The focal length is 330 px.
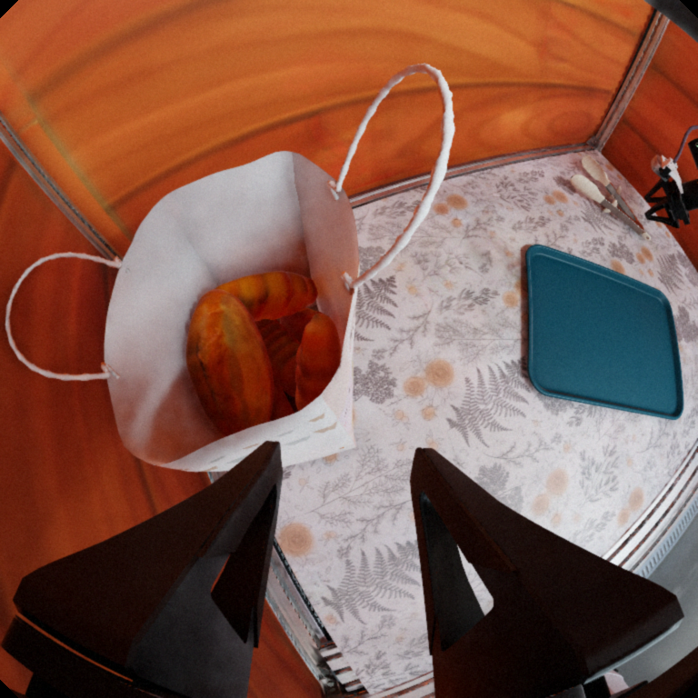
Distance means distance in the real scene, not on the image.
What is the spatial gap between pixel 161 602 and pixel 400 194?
0.620 m

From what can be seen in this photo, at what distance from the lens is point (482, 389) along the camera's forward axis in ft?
1.408

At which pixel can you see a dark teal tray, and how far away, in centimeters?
(611,327), 45.2 centimeters

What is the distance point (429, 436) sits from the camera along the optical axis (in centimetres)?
41.0

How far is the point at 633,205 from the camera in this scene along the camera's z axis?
56.5 centimetres

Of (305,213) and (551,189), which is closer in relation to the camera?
(305,213)

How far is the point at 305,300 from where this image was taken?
38.2 centimetres

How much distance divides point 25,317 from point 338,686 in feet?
1.965

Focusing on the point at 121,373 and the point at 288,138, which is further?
the point at 288,138

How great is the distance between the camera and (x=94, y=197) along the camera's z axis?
1.049 feet

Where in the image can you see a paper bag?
(177,268)

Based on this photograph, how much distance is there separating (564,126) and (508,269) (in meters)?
0.548

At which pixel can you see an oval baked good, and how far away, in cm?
(228,387), 25.7 cm

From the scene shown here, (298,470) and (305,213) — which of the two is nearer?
(305,213)

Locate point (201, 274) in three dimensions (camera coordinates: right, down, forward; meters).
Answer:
(-0.148, -0.075, 0.304)

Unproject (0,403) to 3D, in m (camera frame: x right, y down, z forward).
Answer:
(-0.235, 0.037, 0.132)

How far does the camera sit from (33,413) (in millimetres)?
163

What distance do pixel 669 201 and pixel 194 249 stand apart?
777 mm

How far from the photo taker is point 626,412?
404 millimetres

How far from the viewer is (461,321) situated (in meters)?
0.464
